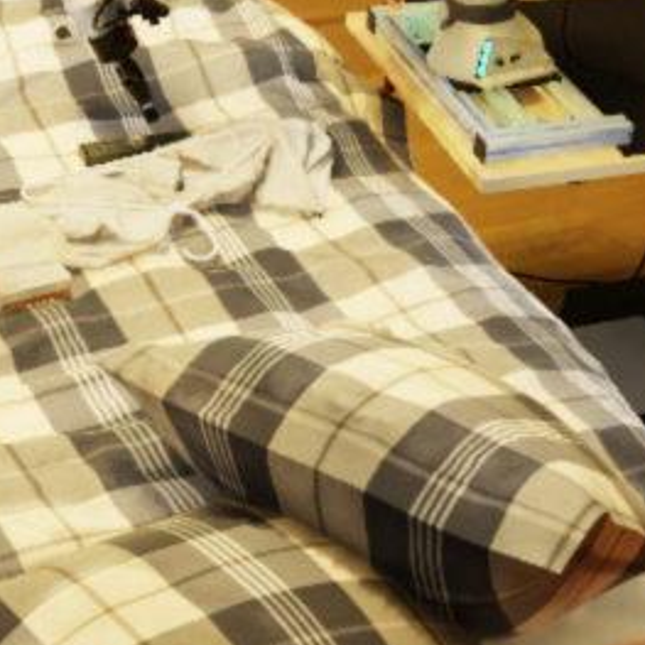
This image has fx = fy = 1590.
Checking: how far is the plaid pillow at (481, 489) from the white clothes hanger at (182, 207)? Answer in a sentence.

The direct distance between the plaid pillow at (481, 489) and the white clothes hanger at (182, 207) works out to 0.98 metres.

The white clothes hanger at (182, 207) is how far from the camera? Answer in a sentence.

The image puts the white clothes hanger at (182, 207) at a depth of 2.49 metres.

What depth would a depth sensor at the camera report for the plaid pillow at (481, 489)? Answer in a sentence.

From where the picture was taken, the plaid pillow at (481, 489) is about 1.65 metres away.

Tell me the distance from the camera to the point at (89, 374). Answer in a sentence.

The point at (89, 374) lies at roughly 2.18 metres from the camera.

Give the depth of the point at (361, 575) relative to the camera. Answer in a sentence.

Relative to the camera, the point at (361, 575) sits at a depth of 1.78 metres.

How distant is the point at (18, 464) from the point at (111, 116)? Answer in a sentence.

The vector from the point at (111, 116) to the point at (18, 464) has a length of 0.92 metres.

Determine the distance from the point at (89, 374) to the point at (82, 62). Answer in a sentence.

distance from the point at (89, 374) to the point at (82, 62) is roughly 0.85 metres

